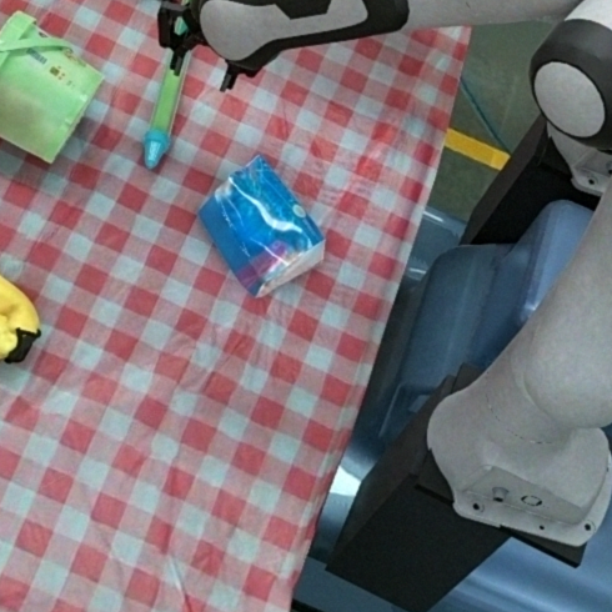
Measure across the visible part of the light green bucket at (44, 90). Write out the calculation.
Real size ≈ 13.1 cm
Edges: (2, 137), (62, 38)
Size in pixels = √((62 - 2)² + (137 - 38)²) = 116 px
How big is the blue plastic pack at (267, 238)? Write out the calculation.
Real size ≈ 14.1 cm
Edges: (227, 178), (294, 278)
Size in pixels = √((294 - 227)² + (278 - 178)²) = 120 px
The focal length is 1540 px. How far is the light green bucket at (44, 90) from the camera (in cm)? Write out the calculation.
Distance from the camera = focal length × real size / size in pixels = 1540 × 13.1 / 116 = 173.9 cm
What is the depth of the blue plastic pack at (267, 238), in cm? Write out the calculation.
Distance from the camera = focal length × real size / size in pixels = 1540 × 14.1 / 120 = 180.9 cm
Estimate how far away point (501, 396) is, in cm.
159.4
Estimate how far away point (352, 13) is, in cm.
135.3
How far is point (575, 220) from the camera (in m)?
1.923
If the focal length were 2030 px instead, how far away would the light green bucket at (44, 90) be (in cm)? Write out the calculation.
Distance from the camera = focal length × real size / size in pixels = 2030 × 13.1 / 116 = 229.2 cm
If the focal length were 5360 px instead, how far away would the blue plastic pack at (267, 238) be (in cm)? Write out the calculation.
Distance from the camera = focal length × real size / size in pixels = 5360 × 14.1 / 120 = 629.8 cm
